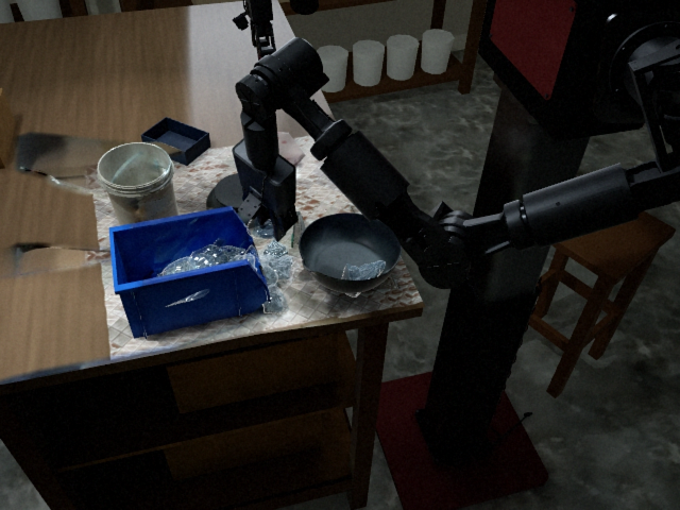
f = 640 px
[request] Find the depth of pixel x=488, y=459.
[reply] 2.01 meters
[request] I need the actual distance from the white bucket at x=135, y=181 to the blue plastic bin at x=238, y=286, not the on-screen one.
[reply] 0.36 meters
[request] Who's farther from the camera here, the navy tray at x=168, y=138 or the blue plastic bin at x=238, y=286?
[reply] The navy tray
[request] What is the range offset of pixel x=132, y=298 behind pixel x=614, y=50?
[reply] 0.16 meters
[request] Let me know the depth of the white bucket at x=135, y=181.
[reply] 1.28 meters
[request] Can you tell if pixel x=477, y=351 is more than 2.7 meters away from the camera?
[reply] No
